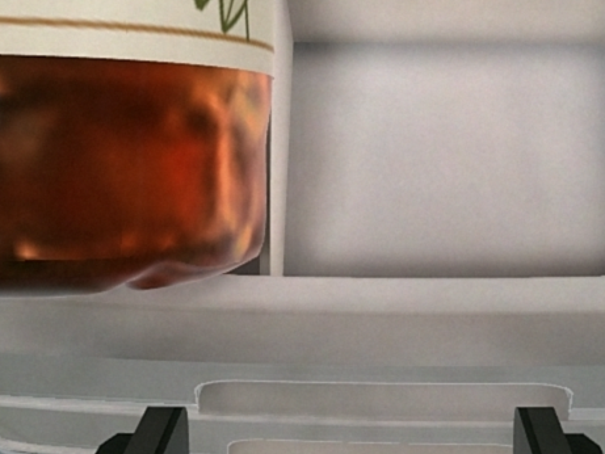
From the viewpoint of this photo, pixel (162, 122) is 14.1 centimeters away.
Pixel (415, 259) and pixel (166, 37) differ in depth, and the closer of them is pixel (166, 37).
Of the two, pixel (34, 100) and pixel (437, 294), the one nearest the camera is pixel (34, 100).
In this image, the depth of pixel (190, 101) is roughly 14.4 centimeters.
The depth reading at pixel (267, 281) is 16.8 centimeters.
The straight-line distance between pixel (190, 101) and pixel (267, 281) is 3.5 centimeters.
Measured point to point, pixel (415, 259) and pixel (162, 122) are 6.4 centimeters apart.
